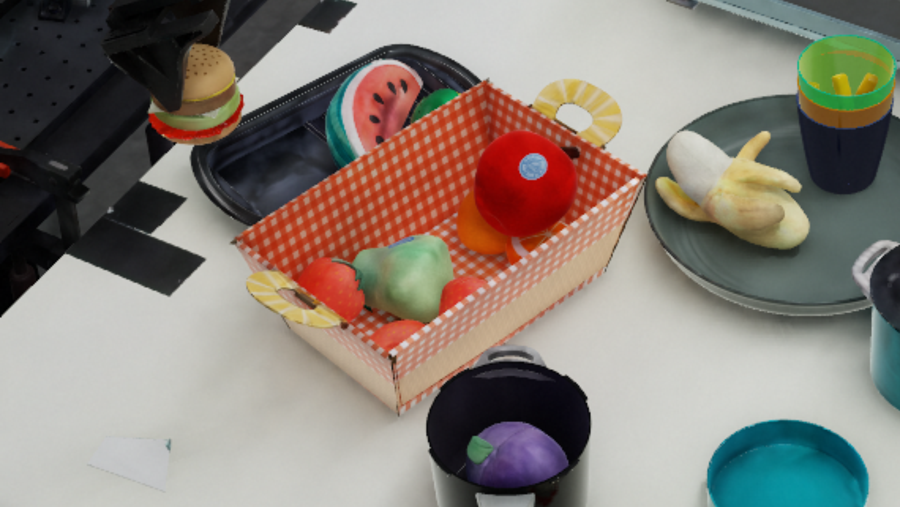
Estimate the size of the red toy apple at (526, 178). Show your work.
Real size ≈ 8.1 cm
Opposite edges: (515, 236), (536, 132)
Size in pixels = √((536 − 515)² + (236 − 132)²) = 106 px
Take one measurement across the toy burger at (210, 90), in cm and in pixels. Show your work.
Real size ≈ 7.8 cm
Opposite edges: (170, 140), (232, 63)
Size in pixels = √((232 − 170)² + (140 − 63)²) = 99 px
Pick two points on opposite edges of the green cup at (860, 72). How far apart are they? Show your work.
Real size ≈ 7.6 cm
Opposite edges: (797, 72), (895, 72)
Size in pixels = 895 − 797 = 98 px
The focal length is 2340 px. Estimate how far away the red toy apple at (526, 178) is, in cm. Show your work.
Depth = focal length × real size ÷ size in pixels = 2340 × 8.1 ÷ 106 = 178.8 cm
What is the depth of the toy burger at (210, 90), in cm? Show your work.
Depth = focal length × real size ÷ size in pixels = 2340 × 7.8 ÷ 99 = 184.4 cm
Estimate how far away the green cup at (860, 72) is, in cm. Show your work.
Depth = focal length × real size ÷ size in pixels = 2340 × 7.6 ÷ 98 = 181.5 cm
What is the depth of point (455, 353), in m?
1.733
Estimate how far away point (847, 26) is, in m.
1.980
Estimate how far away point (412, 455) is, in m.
1.704
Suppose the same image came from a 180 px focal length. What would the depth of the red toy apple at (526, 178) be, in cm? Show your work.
Depth = focal length × real size ÷ size in pixels = 180 × 8.1 ÷ 106 = 13.8 cm
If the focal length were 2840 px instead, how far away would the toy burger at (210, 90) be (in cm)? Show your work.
Depth = focal length × real size ÷ size in pixels = 2840 × 7.8 ÷ 99 = 223.8 cm
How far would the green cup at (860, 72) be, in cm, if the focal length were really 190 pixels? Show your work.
Depth = focal length × real size ÷ size in pixels = 190 × 7.6 ÷ 98 = 14.7 cm
